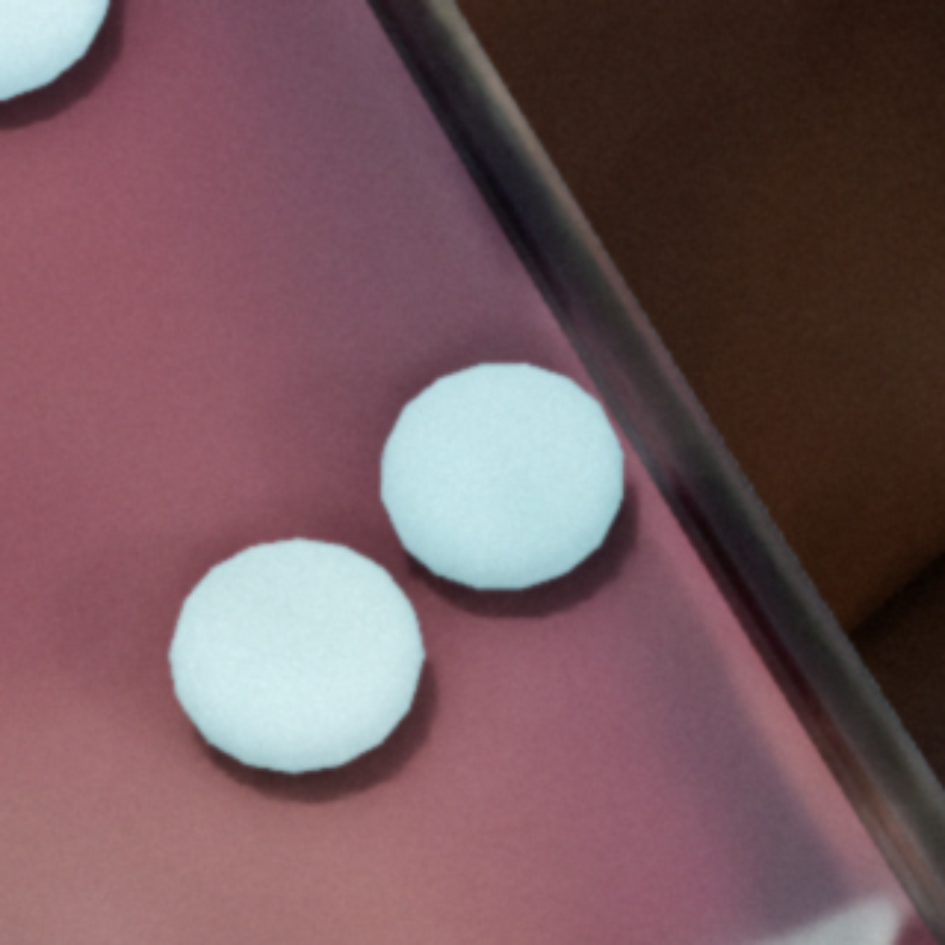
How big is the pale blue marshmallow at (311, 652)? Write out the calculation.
Actual size ≈ 2.3 cm
Endpoints: (174, 676), (419, 635)
Apparent size = sqrt((419 - 174)^2 + (676 - 635)^2) = 248 px
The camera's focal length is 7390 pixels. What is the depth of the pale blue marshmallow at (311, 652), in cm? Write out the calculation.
Depth = focal length * actual size / apparent size = 7390 * 2.3 / 248 = 68.5 cm
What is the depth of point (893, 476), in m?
1.409
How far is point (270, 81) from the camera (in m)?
0.731
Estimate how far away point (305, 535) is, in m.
0.702
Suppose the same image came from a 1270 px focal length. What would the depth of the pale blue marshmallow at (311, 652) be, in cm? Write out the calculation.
Depth = focal length * actual size / apparent size = 1270 * 2.3 / 248 = 11.8 cm
